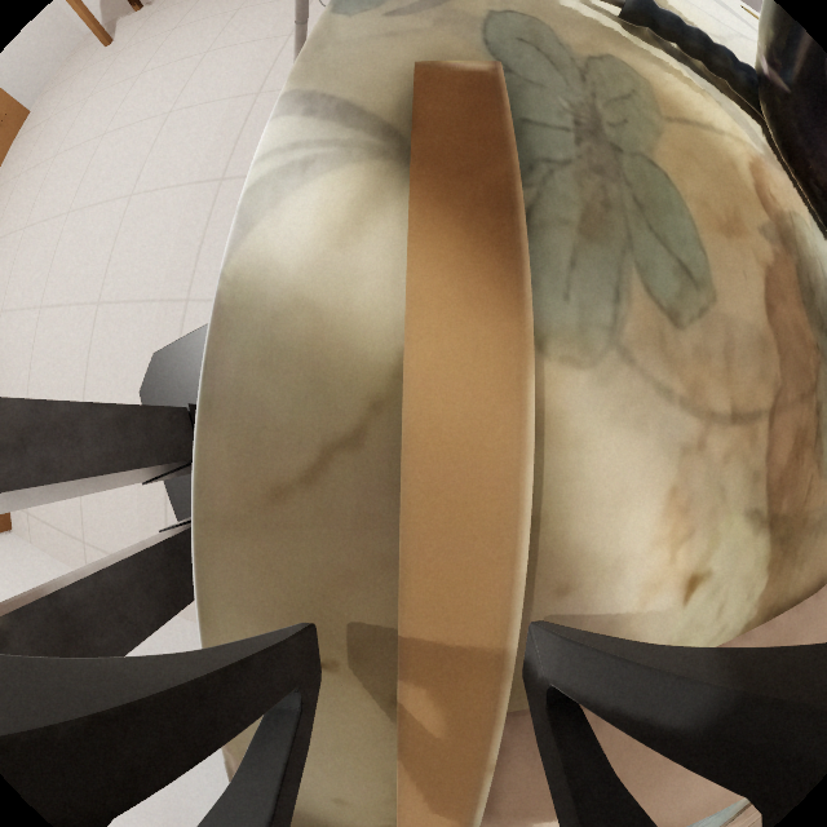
Comparing the surface at <162, 569> with the surface at <80, 615>, the fingertips are nearer to the surface at <80, 615>.
For a straight-on approach to the surface at <150, 461>, shift the end effector 18 cm to the left and 2 cm up.
From the lens, the surface at <150, 461> is about 21 cm away.
